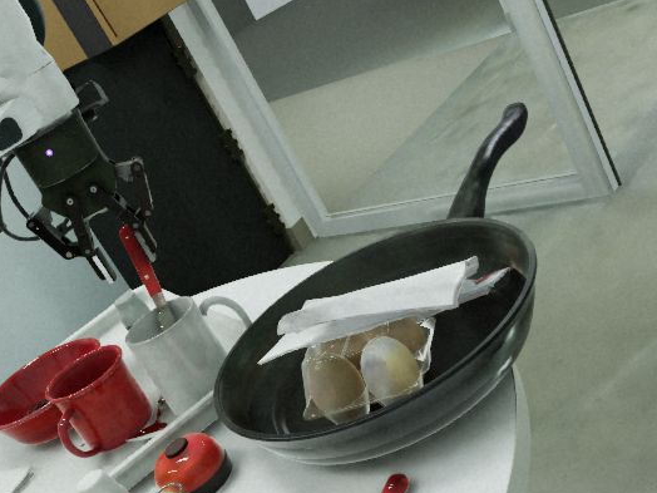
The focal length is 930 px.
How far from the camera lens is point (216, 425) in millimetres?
906

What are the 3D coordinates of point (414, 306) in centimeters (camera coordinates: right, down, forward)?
(6.5, 4.6, 70.9)

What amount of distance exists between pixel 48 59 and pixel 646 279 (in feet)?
5.275

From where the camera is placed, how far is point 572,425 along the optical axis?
1811 mm

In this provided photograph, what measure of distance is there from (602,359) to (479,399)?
1316mm

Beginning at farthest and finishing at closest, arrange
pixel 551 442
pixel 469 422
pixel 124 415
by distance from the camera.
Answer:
1. pixel 551 442
2. pixel 124 415
3. pixel 469 422

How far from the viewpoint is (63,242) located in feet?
3.107

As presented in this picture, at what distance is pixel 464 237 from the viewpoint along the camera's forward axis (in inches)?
35.50

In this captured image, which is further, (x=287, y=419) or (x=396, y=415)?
(x=287, y=419)

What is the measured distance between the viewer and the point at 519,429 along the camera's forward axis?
68.8 centimetres

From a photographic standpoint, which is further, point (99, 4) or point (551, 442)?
point (99, 4)

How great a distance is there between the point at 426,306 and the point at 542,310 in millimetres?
1580

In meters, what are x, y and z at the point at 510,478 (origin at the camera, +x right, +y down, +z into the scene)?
(0.126, 0.160, 0.640)

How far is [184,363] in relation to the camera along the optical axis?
0.913 meters

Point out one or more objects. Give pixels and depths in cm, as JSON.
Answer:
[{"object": "white towel", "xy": [381, 299], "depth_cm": 71.9}]

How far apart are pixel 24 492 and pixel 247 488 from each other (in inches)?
12.62

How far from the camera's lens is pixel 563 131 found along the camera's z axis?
2513 millimetres

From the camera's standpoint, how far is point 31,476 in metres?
0.994
